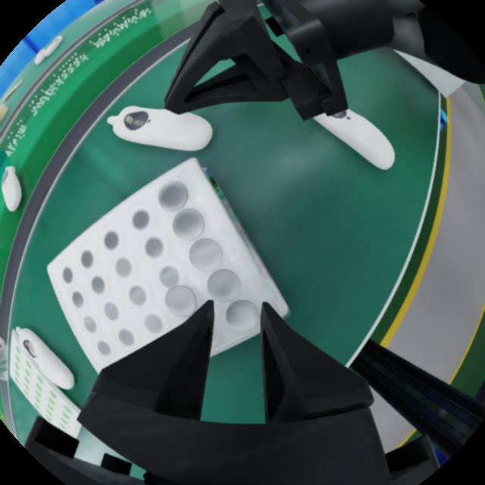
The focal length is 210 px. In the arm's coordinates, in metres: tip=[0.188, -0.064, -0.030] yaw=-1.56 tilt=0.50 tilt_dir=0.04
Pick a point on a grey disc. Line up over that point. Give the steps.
Grey disc: at (205, 254)
Going straight down, the gripper lands at: (238, 307)
Offset right in the image ≈ -0.020 m
Offset up in the image ≈ 0.030 m
Image right, in the arm's axes = (cos(yaw), sin(yaw)) = (cos(-1.56), sin(-1.56)) = (0.011, -1.000)
Image up, in the arm's axes = (-sin(yaw), cos(yaw)) = (1.000, 0.011)
Move = offset right × image right + offset up × image up = -0.020 × (0.011, -1.000) + 0.030 × (1.000, 0.011) = (0.030, 0.020) m
Target = tip + move = (0.188, -0.064) + (0.030, 0.020) = (0.218, -0.044) m
Length of the move = √(0.030² + 0.020²) = 0.036 m
Already lined up (within 0.02 m)? 0.036 ≥ 0.02, so no
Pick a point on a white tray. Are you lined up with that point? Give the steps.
White tray: at (139, 245)
Going straight down, the gripper lands at: (238, 307)
Offset right in the image ≈ -0.065 m
Offset up in the image ≈ 0.034 m
Image right, in the arm's axes = (cos(yaw), sin(yaw)) = (cos(-1.56), sin(-1.56)) = (0.011, -1.000)
Image up, in the arm's axes = (-sin(yaw), cos(yaw)) = (1.000, 0.011)
Move = offset right × image right + offset up × image up = -0.065 × (0.011, -1.000) + 0.034 × (1.000, 0.011) = (0.033, 0.065) m
Target = tip + move = (0.188, -0.064) + (0.033, 0.065) = (0.221, 0.001) m
Length of the move = √(0.033² + 0.065²) = 0.073 m
Lined up (within 0.02 m)? 0.073 ≥ 0.02, so no
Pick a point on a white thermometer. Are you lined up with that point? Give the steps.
White thermometer: at (362, 131)
Going straight down, the gripper lands at: (238, 307)
Offset right in the image ≈ 0.101 m
Offset up in the image ≈ 0.141 m
Image right, in the arm's axes = (cos(yaw), sin(yaw)) = (cos(-1.56), sin(-1.56)) = (0.011, -1.000)
Image up, in the arm's axes = (-sin(yaw), cos(yaw)) = (1.000, 0.011)
Move = offset right × image right + offset up × image up = 0.101 × (0.011, -1.000) + 0.141 × (1.000, 0.011) = (0.142, -0.099) m
Target = tip + move = (0.188, -0.064) + (0.142, -0.099) = (0.330, -0.163) m
Length of the move = √(0.142² + (-0.099)²) = 0.173 m
Lined up (within 0.02 m)? 0.173 ≥ 0.02, so no
